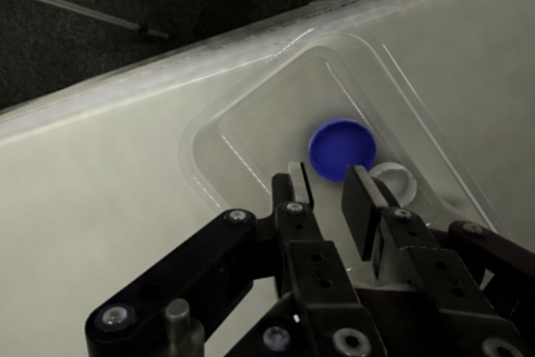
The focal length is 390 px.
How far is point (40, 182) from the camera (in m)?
0.271
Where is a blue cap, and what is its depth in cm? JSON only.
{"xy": [338, 135], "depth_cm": 24.3}
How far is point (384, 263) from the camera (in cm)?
11.7
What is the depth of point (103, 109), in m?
0.252
